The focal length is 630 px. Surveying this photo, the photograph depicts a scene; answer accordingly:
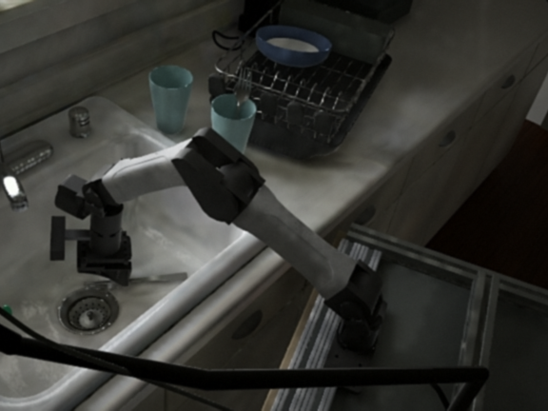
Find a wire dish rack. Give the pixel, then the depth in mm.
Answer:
(338,25), 1527 mm

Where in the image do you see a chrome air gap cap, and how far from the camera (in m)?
[81, 115], 1.273 m

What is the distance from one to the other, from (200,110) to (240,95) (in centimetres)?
19.3

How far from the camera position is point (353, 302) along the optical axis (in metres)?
0.976

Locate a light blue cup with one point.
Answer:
[172, 119]

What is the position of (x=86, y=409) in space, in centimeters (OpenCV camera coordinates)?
(-26.5, 28.8, 89.0)

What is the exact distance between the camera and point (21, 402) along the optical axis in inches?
34.01

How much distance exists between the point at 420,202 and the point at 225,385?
4.706 ft

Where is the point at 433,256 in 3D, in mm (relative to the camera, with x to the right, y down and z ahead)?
(308, 98, 1235)

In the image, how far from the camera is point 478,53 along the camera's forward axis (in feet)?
5.895

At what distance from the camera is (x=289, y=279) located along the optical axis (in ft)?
4.187

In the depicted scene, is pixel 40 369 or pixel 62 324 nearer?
pixel 40 369

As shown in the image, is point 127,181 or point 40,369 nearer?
point 127,181

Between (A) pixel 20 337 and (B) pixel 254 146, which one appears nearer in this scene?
(A) pixel 20 337

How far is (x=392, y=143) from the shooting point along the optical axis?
4.722ft

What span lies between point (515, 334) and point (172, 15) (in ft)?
3.511

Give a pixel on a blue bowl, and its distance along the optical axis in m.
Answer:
[289,60], 1.427 m

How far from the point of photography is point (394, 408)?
3.330 ft

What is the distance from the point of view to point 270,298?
4.076ft

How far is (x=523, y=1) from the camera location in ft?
6.878

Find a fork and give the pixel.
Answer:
(173, 277)

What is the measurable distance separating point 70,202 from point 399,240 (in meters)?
0.627
